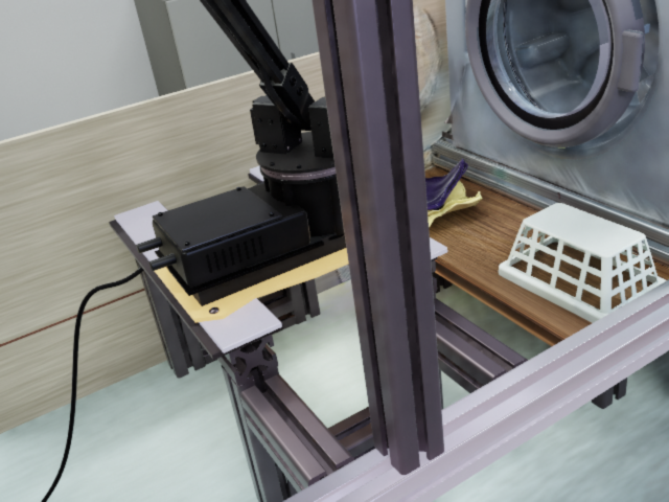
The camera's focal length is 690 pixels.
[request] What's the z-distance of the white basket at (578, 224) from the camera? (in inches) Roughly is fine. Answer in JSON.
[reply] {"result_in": 28}
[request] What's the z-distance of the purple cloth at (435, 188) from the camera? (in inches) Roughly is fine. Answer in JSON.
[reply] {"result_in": 36}
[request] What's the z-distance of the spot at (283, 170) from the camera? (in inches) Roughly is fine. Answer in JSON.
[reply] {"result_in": 24}
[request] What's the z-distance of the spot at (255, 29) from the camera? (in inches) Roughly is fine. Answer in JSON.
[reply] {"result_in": 21}
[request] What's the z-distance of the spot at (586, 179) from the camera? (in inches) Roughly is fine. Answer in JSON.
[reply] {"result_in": 31}
